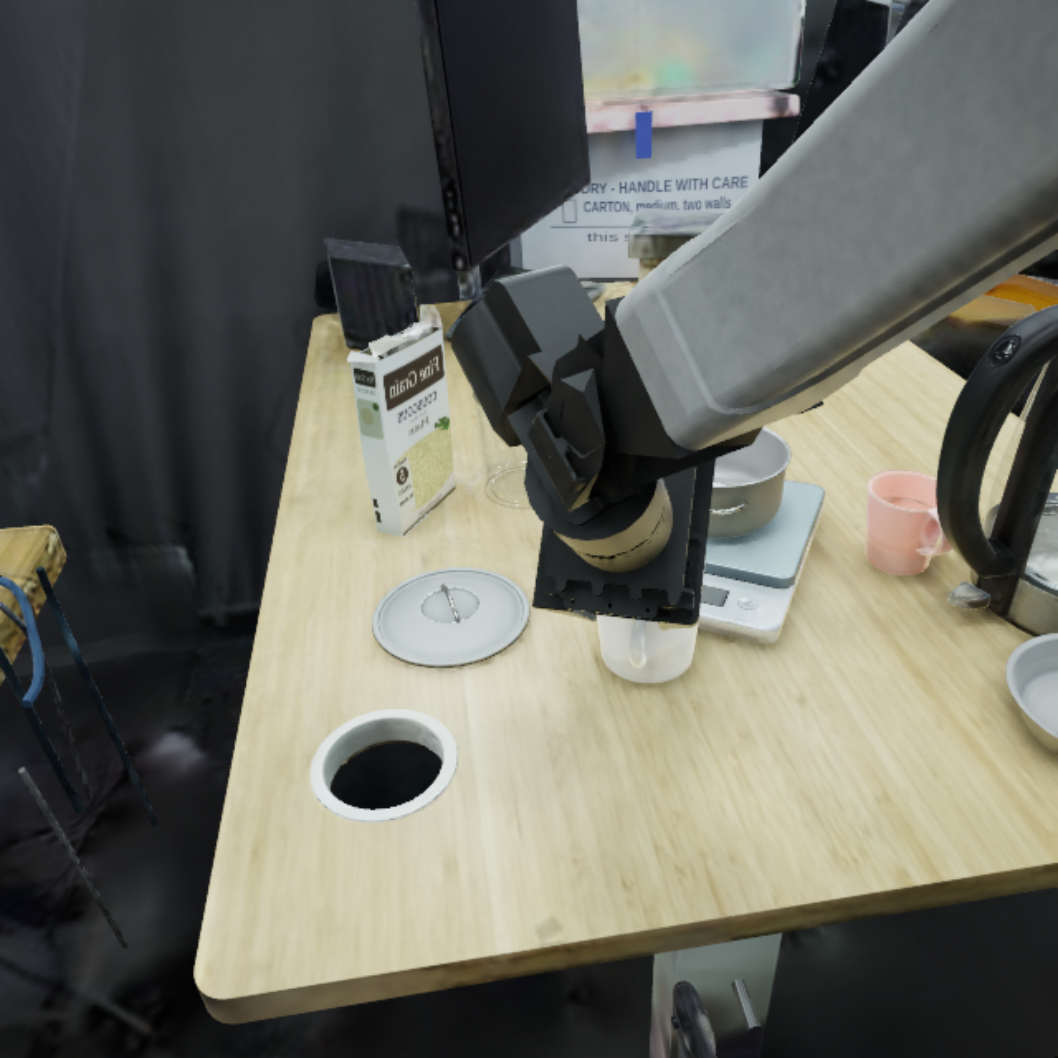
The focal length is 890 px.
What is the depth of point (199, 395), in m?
1.633
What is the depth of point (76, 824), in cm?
153.3
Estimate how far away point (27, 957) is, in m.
1.326
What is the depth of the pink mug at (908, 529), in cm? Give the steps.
True size ≈ 8.4 cm
Endpoints: (908, 469), (908, 574)
Apparent size = 574 - 469 = 105 px
Depth = focal length × true size / apparent size = 890 × 8.4 / 105 = 71.2 cm
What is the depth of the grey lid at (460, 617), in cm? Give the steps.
True size ≈ 12.0 cm
Endpoints: (372, 617), (528, 617)
Apparent size = 528 - 372 = 156 px
Depth = focal length × true size / apparent size = 890 × 12.0 / 156 = 68.5 cm
